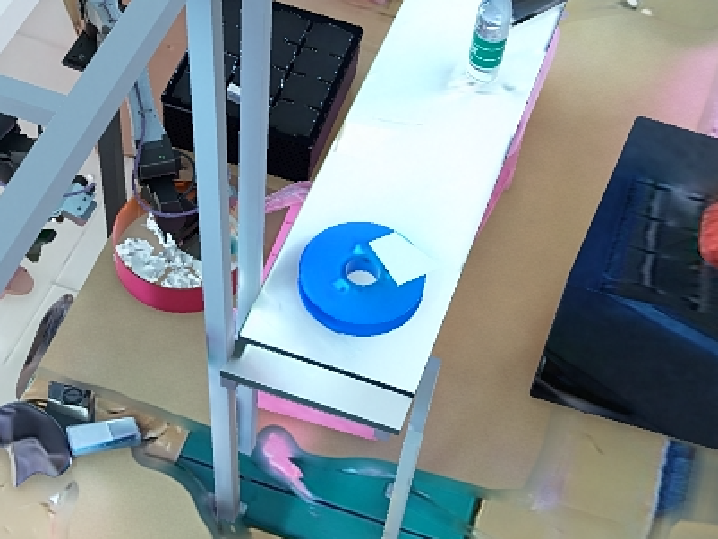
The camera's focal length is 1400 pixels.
Of the two, the water bottle seen at (486, 65) and the black plastic tray seen at (283, 52), which is closest to the camera?
1: the black plastic tray 2: the water bottle
Answer: 2
What distance is the point at (679, 375) from the camera at?
1: 5.0 ft 2: 14.1 ft 3: 8.4 ft 4: 2.9 ft
Answer: 3
Along the viewing direction, how far away is the point at (162, 289)?
1: 16.6 ft 2: 9.0 ft 3: 2.7 ft 4: 4.9 ft
Answer: 2
What depth does the camera see the point at (496, 31) at?
1: 3.9 ft 2: 8.1 ft
Answer: 2
